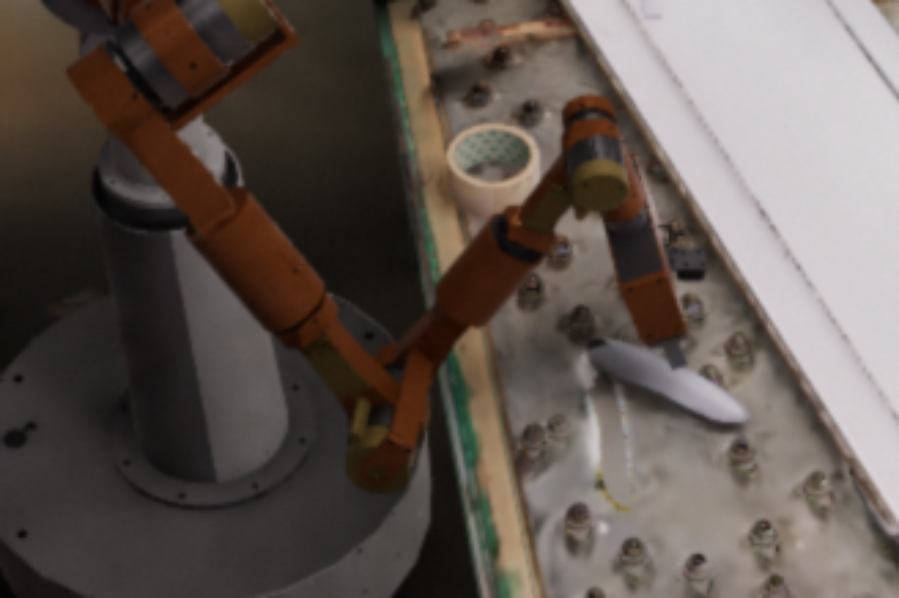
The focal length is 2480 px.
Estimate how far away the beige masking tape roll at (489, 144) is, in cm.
250.7
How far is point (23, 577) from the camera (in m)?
2.93
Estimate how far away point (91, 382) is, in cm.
306.8
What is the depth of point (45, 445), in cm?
300.2
